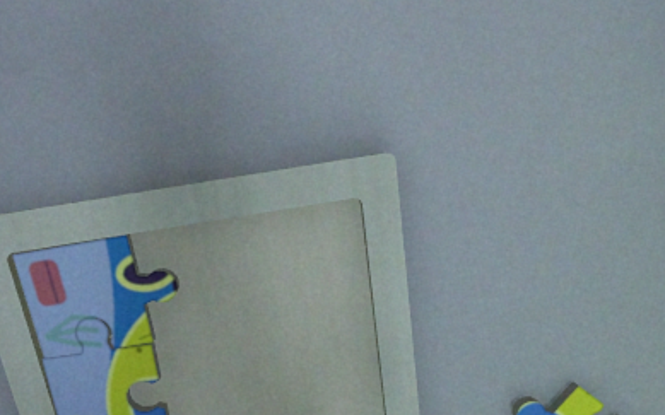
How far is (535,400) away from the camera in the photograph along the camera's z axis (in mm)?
127

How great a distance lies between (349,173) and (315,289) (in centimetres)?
3.1

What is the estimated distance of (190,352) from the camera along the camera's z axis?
11.0 centimetres

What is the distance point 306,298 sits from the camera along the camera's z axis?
113 mm

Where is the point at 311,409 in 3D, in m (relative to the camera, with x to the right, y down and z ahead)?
(-0.006, 0.057, 0.117)

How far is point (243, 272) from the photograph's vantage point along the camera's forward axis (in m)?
0.110

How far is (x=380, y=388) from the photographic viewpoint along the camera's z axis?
0.119 metres

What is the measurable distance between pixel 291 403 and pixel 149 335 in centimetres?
4.3

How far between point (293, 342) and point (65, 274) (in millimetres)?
60

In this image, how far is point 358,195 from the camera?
0.110m

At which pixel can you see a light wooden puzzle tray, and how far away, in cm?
(286, 345), 11.4 cm

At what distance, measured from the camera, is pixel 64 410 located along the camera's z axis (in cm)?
10.4

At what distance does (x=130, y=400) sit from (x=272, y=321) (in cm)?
4.4

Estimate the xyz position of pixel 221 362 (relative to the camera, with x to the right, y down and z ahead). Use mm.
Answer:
(-30, 42, 111)

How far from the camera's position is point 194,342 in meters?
0.110
